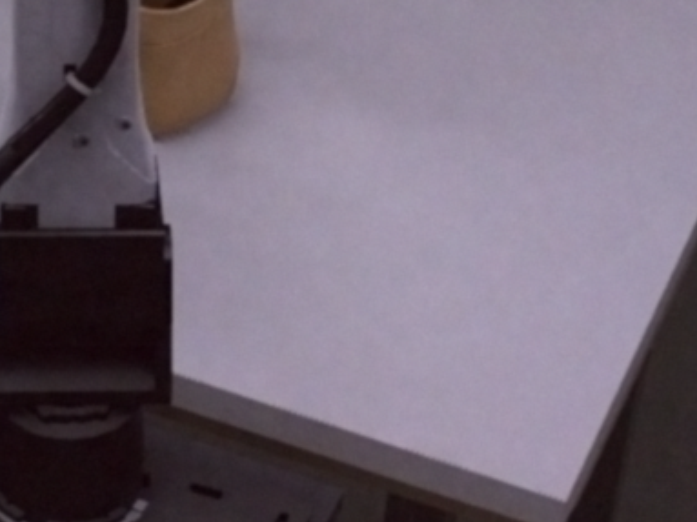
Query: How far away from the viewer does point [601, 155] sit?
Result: 1.46 metres.
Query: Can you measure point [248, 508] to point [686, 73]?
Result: 0.41 metres.
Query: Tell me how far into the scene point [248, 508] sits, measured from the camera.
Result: 1.24 metres.
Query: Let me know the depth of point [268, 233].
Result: 1.40 metres.
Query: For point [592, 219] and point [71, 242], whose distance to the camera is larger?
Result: Point [592, 219].
